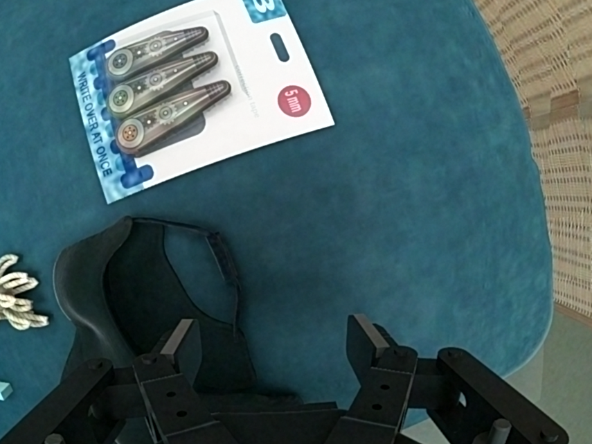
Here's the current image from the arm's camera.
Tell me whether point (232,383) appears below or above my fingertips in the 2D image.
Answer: Below
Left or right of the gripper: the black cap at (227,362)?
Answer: Left
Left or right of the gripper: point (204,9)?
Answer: Left
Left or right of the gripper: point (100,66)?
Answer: Left
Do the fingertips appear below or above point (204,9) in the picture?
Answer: Below
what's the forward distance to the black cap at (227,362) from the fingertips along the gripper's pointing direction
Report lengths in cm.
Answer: About 8 centimetres
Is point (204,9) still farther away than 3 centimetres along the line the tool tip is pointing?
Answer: Yes
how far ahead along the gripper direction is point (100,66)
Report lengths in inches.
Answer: About 3 inches
